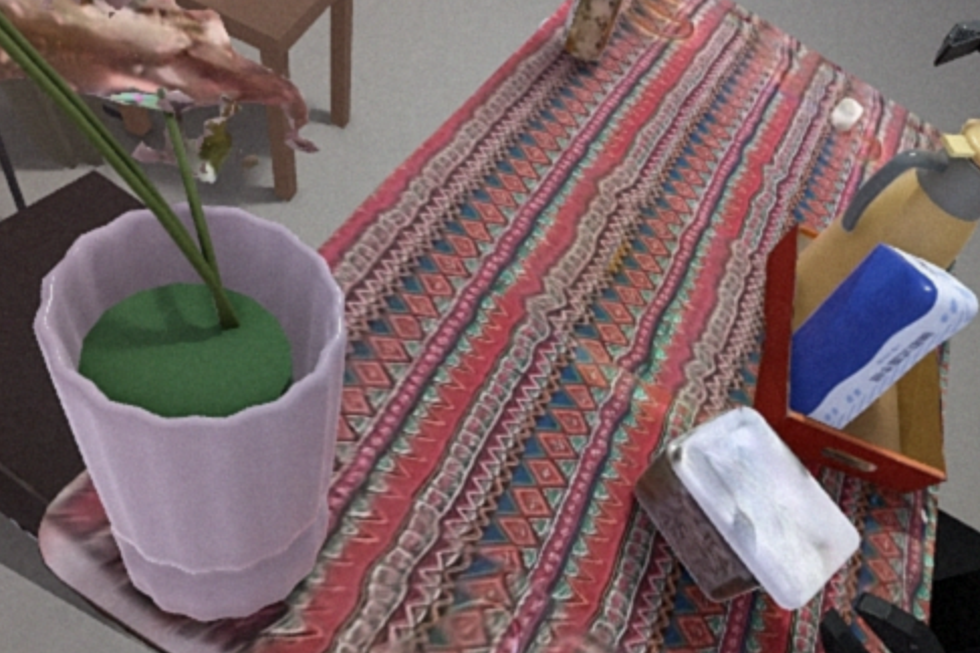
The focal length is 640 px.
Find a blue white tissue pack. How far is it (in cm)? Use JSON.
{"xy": [910, 315], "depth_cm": 59.2}
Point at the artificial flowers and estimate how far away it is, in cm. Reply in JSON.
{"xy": [158, 65], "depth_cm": 35.8}
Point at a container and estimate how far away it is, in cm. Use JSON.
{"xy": [658, 476], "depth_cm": 61.1}
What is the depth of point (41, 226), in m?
0.882
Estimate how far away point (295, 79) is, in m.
1.780
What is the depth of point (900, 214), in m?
0.686
